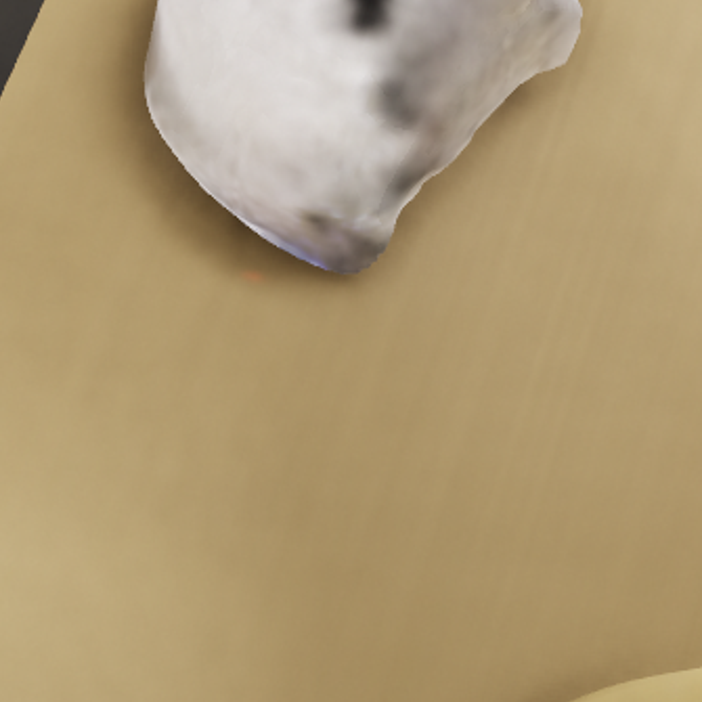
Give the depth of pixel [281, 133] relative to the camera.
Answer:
37.2 cm
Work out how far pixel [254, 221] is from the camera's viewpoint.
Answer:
40.1 cm
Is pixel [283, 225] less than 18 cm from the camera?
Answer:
nope
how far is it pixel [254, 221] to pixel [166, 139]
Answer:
3.0 cm
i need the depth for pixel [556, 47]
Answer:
39.4 cm
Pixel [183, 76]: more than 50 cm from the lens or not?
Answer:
nope
